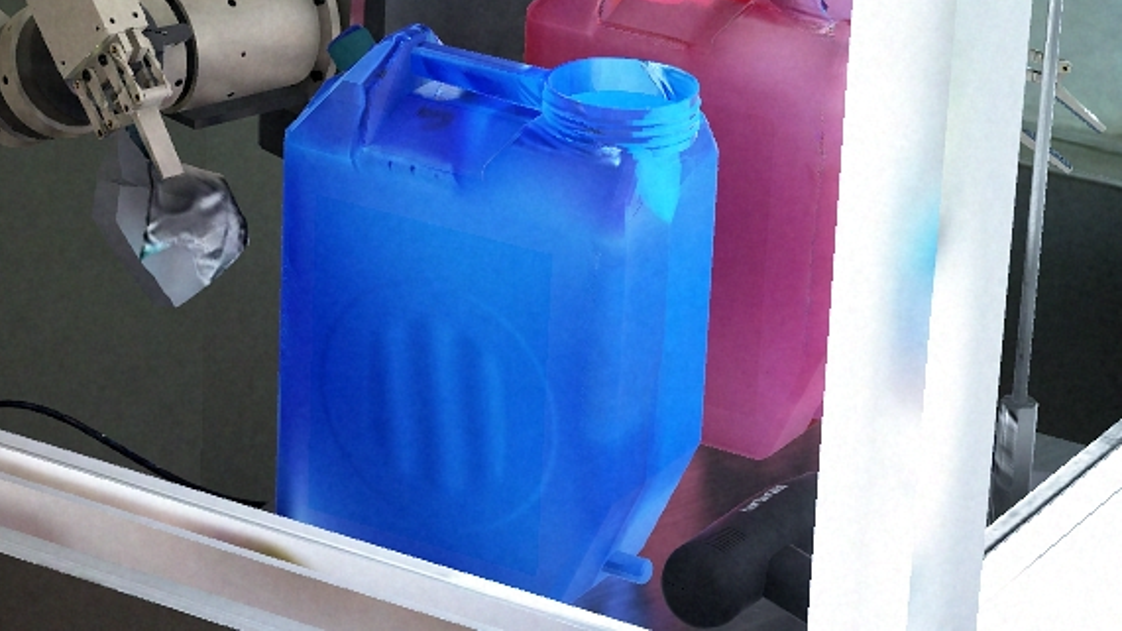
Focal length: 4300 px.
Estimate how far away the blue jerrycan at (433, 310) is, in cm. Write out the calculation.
Actual size ≈ 33.2 cm
Edge pixels: (281, 301), (707, 327)
Apparent size = √((707 − 281)² + (327 − 301)²) = 427 px
Depth = focal length × actual size / apparent size = 4300 × 33.2 / 427 = 334.3 cm
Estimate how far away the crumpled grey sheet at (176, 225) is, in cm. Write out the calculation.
Actual size ≈ 13.7 cm
Edge pixels: (112, 140), (216, 277)
Apparent size = √((216 − 112)² + (277 − 140)²) = 172 px
Depth = focal length × actual size / apparent size = 4300 × 13.7 / 172 = 342.5 cm
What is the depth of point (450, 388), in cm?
328.6
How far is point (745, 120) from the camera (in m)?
3.512
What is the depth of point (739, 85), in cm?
350.5
